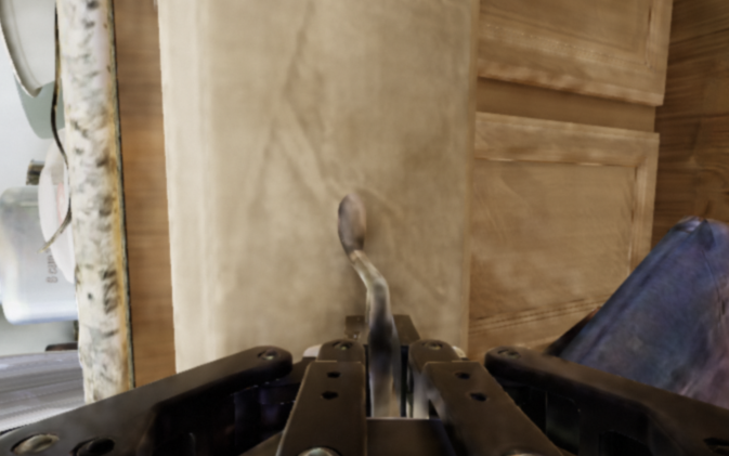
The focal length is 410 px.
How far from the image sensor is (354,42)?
152 millimetres

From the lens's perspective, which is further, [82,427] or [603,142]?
[603,142]

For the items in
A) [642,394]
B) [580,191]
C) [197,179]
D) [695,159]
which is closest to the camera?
[642,394]

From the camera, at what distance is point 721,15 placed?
2.270 ft

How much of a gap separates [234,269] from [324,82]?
7.4 centimetres

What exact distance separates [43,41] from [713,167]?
3.150 feet

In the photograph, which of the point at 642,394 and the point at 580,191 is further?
the point at 580,191

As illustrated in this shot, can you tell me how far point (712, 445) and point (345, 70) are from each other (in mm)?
140

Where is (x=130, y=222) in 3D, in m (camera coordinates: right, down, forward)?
(-0.200, -0.004, 0.343)

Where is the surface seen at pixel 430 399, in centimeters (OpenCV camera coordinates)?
(1.3, 3.3, 7.8)

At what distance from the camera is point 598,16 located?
579mm

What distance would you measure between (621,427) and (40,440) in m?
0.099

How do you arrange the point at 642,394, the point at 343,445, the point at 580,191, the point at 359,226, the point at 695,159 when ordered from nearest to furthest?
the point at 343,445, the point at 642,394, the point at 359,226, the point at 580,191, the point at 695,159

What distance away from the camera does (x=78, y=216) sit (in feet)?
0.958

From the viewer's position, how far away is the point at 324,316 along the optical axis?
0.513 feet

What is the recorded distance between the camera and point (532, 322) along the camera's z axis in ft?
1.829

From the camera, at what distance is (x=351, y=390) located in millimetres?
70

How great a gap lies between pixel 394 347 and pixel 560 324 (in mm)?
535

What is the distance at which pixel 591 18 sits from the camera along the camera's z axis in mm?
574

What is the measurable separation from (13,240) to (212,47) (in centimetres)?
56.6

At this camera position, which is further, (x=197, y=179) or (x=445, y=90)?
(x=445, y=90)

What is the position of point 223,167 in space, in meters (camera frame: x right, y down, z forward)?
(-0.046, -0.020, 0.133)

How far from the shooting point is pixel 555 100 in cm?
57.5
